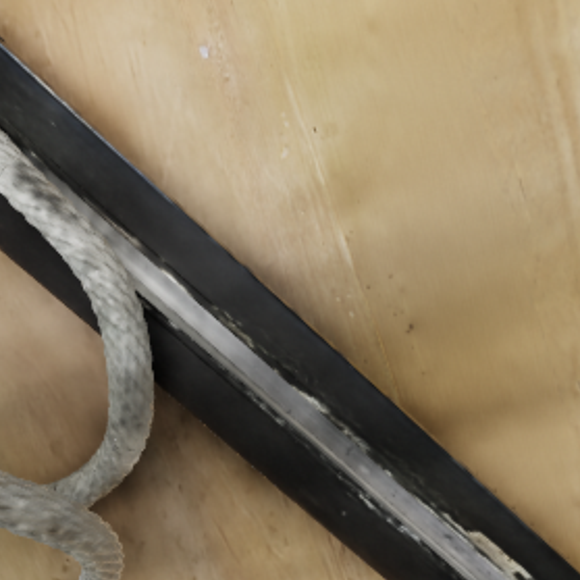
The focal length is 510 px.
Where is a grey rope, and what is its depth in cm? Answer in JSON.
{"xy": [36, 508], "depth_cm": 18.4}
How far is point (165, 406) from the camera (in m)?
0.252
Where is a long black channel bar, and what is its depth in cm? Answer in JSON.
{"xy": [302, 416], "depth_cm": 24.7}
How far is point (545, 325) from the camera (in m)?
0.245
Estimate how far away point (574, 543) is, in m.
0.266
